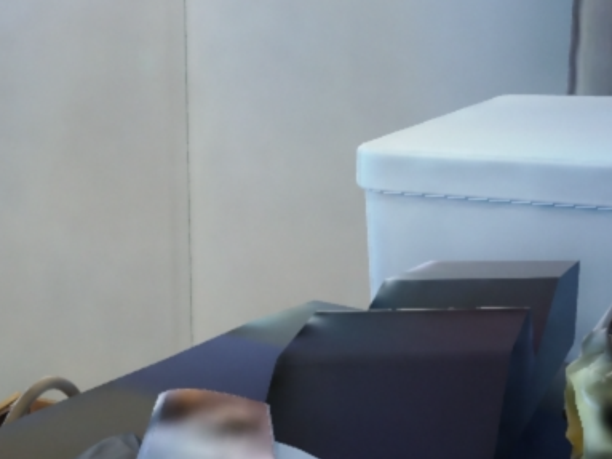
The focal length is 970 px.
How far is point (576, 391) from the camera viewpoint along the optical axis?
6.93 inches

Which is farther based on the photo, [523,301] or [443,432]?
[523,301]

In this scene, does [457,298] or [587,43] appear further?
[587,43]

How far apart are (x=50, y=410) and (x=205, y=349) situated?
100 millimetres

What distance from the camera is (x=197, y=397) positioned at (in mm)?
148

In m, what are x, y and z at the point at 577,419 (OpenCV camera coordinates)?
(0.051, 0.036, 0.187)

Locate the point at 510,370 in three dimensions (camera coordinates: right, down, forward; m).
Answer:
(0.053, 0.036, 0.256)

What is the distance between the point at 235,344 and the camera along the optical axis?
15.71 inches

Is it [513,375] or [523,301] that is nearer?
[513,375]

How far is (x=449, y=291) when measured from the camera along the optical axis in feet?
1.06

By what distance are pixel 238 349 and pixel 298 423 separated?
156 millimetres

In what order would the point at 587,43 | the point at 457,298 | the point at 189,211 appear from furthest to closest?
the point at 189,211, the point at 587,43, the point at 457,298

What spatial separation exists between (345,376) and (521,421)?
2.60 inches

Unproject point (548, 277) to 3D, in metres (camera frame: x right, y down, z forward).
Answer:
(0.082, 0.016, 0.336)

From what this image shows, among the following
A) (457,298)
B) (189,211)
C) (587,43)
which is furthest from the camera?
(189,211)

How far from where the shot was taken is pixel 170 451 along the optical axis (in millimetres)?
143

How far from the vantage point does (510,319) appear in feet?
0.89

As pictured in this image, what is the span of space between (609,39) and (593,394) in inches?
33.84

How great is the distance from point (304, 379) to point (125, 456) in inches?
3.64

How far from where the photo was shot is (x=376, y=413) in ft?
0.80

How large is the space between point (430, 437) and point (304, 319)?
22.1 centimetres

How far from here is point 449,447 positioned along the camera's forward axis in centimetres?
24.2

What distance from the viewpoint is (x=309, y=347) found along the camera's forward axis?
25.0 cm
